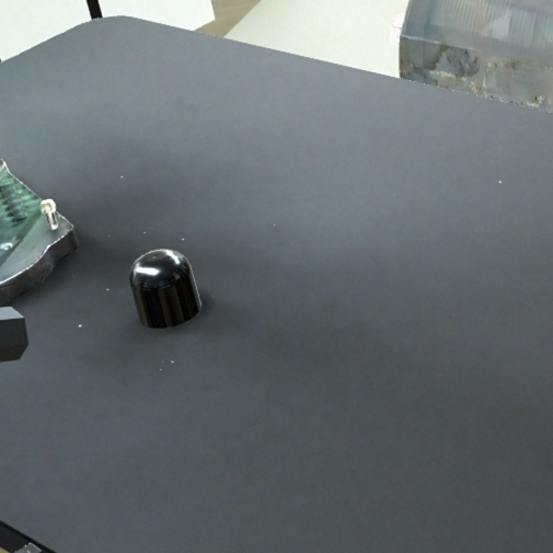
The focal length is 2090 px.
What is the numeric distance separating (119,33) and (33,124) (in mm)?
231

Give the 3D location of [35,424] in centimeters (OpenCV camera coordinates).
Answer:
(-18.4, 11.3, 159.7)

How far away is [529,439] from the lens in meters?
1.438

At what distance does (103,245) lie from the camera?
72.86 inches

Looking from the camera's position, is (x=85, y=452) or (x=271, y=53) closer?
(x=85, y=452)

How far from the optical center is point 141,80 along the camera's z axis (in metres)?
2.185

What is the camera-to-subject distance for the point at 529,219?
67.90 inches

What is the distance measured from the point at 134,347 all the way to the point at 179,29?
70.8 centimetres

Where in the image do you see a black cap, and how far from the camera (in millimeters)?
[169, 298], 1678 millimeters

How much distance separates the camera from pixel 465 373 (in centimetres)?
153.1

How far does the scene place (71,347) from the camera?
169.4cm

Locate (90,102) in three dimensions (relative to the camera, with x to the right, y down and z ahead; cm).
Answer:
(-19.3, -18.0, 216.1)

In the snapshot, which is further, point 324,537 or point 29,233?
point 29,233

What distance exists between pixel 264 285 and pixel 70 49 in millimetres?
683

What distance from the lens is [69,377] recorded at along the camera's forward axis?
165.1cm

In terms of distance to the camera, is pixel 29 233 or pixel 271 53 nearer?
pixel 29 233

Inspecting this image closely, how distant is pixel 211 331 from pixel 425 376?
208 mm

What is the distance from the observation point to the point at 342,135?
1954mm
